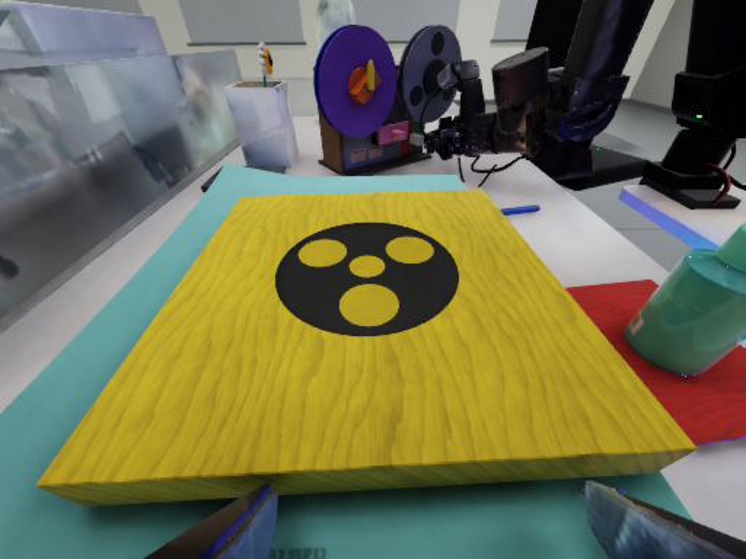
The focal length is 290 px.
Is the teal spray bottle near [673, 315] less than 4 in from the gripper's fingertips? Answer: no
What lateral and vertical jog brings the TCP onto the line toward the point at [118, 259]? Answer: 11.2 in to the left, then 3.4 in up
fingertips to the point at [128, 497] under 4 in? Answer: yes
State the distance between the gripper fingertips and the point at [338, 399]. Answer: 1.1 in
